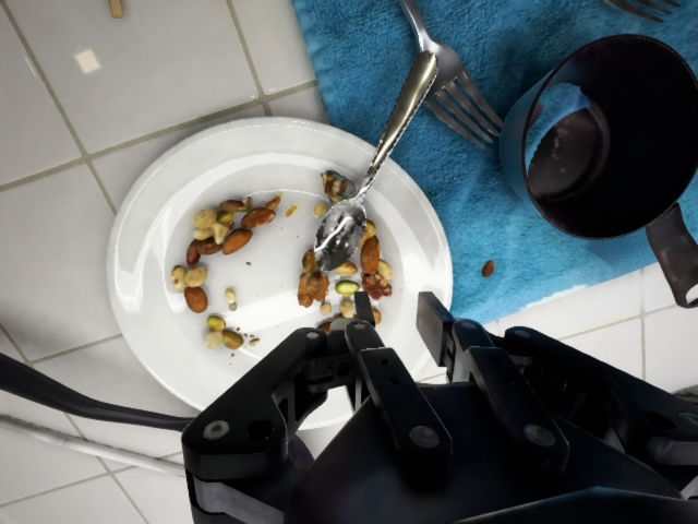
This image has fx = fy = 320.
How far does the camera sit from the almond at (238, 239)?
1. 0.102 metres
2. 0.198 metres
2

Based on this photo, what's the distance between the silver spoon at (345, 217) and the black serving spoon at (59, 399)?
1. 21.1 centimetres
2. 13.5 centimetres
1

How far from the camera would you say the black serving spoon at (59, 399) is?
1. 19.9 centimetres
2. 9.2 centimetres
1

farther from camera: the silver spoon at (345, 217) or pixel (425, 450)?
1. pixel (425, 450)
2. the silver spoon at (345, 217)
2

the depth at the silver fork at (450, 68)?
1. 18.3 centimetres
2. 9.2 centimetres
1

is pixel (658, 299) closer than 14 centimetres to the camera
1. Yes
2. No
2

